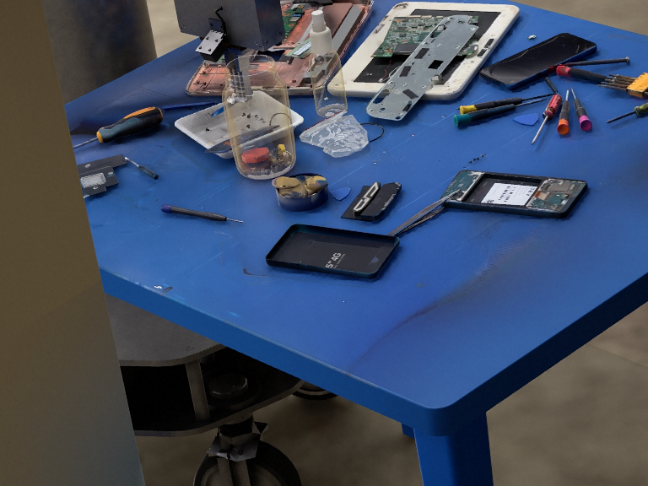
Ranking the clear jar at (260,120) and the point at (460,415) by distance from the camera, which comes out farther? From the camera's viewpoint, the farther of the clear jar at (260,120) and the point at (460,415) is the clear jar at (260,120).
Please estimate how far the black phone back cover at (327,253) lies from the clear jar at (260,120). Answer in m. distance from the black phone back cover at (327,253) to the clear jar at (260,120) is roughly 0.23 m
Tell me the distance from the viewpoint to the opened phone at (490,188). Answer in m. Relative to the camera, the opened phone at (490,188) sits at a depth of 2.85 m.
